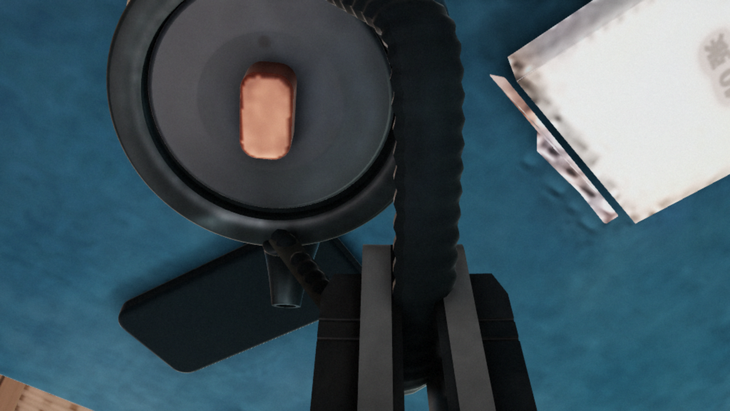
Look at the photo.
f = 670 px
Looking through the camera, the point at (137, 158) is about 0.167 metres away.
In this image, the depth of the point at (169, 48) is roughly 0.154 metres.
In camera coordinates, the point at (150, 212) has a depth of 0.286 metres.
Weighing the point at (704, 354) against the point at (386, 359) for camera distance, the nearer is the point at (386, 359).
